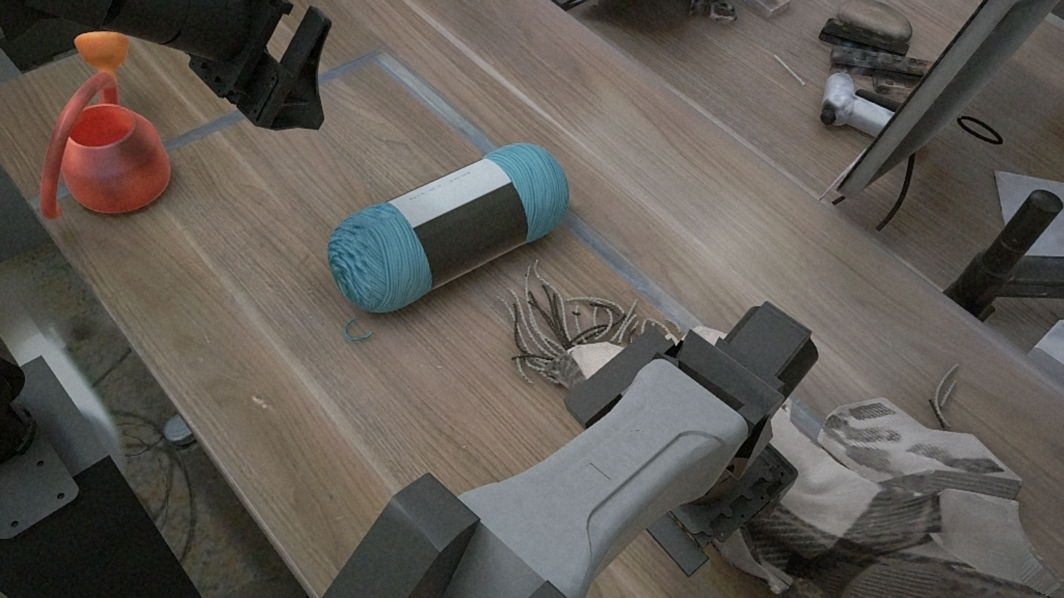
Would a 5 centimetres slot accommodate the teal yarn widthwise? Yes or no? No.
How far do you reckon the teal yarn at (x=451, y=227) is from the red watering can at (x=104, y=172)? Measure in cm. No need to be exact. About 37 centimetres.
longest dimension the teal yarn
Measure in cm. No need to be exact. About 27 centimetres.
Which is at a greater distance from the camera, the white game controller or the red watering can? The white game controller.
